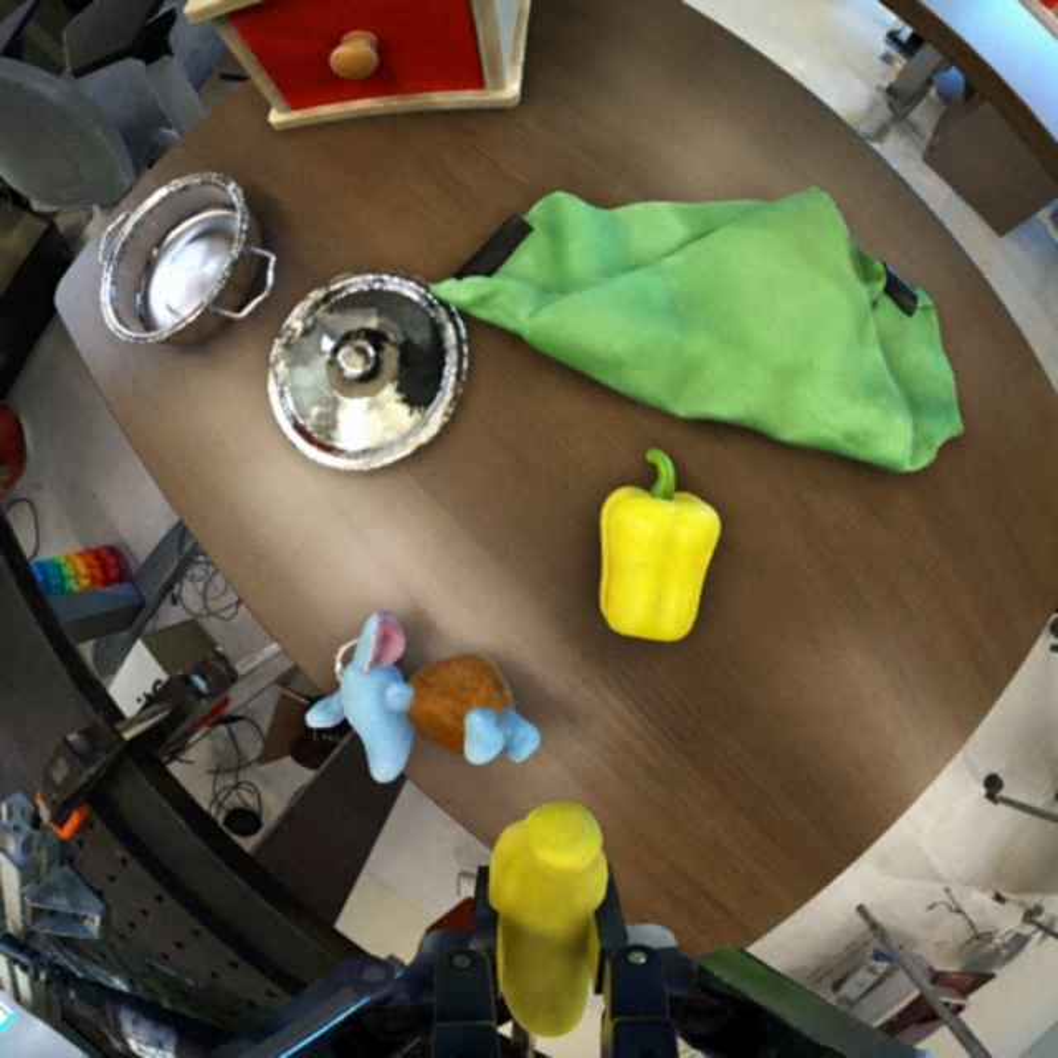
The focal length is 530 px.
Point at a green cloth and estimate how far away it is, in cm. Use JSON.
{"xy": [706, 280], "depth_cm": 21.6}
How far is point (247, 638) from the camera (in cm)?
94.5
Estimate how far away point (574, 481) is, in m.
0.230
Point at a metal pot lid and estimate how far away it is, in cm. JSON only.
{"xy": [336, 404], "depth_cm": 22.7}
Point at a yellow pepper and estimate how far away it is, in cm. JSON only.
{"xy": [642, 587], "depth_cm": 19.2}
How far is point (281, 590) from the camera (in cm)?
23.4
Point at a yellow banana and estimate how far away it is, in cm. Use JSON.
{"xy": [559, 843], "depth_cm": 8.7}
